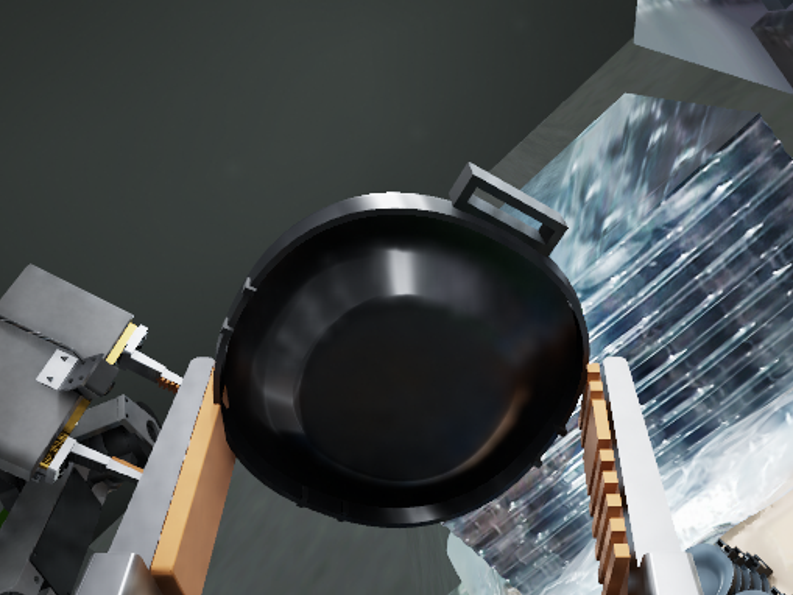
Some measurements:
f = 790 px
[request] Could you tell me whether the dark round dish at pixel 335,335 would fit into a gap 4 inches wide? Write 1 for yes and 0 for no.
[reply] 1
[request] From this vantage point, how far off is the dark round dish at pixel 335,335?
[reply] Approx. 5 inches
